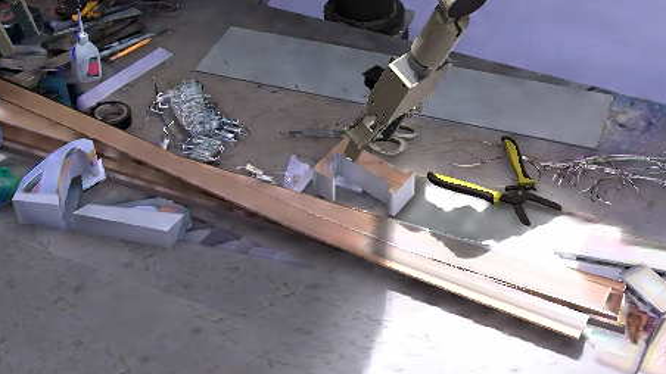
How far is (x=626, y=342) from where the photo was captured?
1.57 m

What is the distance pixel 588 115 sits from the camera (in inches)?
76.16

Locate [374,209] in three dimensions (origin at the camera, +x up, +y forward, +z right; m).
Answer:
(-0.030, 1.772, 0.055)

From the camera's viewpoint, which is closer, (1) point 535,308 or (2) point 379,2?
(1) point 535,308

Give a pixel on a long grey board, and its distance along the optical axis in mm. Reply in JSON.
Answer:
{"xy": [498, 96], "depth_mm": 1976}

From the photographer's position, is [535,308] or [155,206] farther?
[155,206]

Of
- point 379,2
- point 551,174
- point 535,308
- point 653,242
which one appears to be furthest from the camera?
point 379,2

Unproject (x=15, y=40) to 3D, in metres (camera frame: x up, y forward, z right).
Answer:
(0.230, 2.103, -0.497)

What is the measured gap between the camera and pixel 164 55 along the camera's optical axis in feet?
6.82

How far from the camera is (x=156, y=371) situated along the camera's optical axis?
5.046ft

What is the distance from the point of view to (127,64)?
2.07 metres

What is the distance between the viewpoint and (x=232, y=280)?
1.66 m

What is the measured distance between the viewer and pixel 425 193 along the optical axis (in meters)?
1.80

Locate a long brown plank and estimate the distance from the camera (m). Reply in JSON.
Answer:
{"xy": [492, 296], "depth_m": 1.591}

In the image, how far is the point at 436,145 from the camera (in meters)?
1.89

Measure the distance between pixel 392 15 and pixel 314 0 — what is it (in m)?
0.67

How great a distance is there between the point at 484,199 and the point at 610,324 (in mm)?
279

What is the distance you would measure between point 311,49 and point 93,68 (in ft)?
1.10

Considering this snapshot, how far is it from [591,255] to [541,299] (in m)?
0.12
